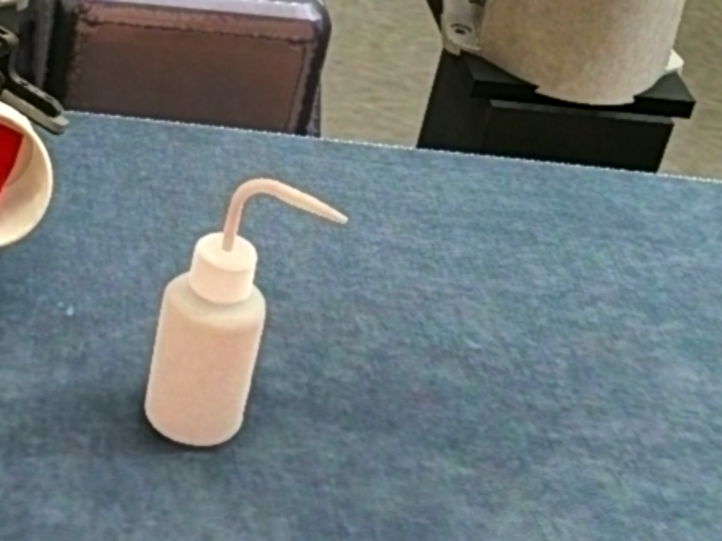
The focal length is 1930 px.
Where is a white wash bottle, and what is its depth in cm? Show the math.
Position in the image: (226, 351)
Endpoints: (154, 350), (252, 370)
Size in pixels = √((252 − 154)² + (370 − 350)²) = 100 px
Actual size ≈ 5.2 cm
Depth = focal length × actual size / size in pixels = 1930 × 5.2 / 100 = 100.4 cm
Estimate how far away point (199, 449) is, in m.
1.011
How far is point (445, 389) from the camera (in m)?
1.092
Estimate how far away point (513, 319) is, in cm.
116.3
